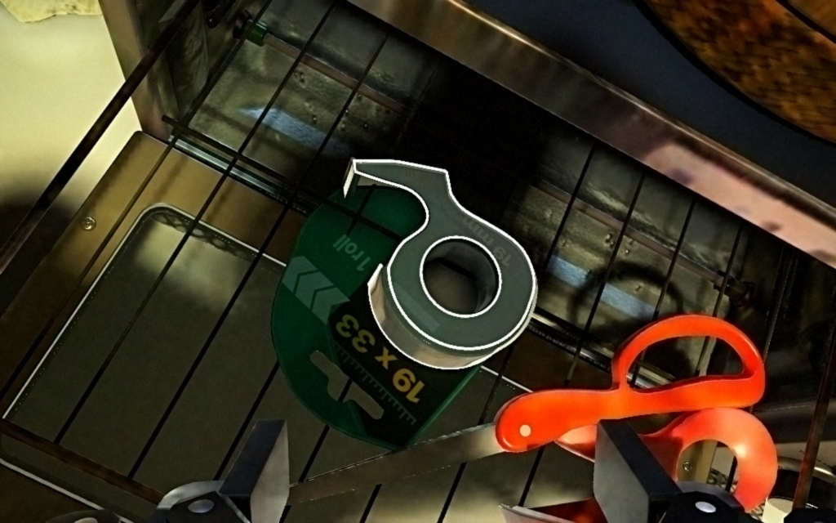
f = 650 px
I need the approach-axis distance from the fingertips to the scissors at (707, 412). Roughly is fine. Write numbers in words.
Nine centimetres.

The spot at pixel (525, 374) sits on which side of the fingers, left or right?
Right.

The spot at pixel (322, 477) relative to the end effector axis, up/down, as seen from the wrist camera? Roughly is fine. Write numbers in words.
Down four centimetres.

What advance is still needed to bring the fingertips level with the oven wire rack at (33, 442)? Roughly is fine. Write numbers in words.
Four centimetres.

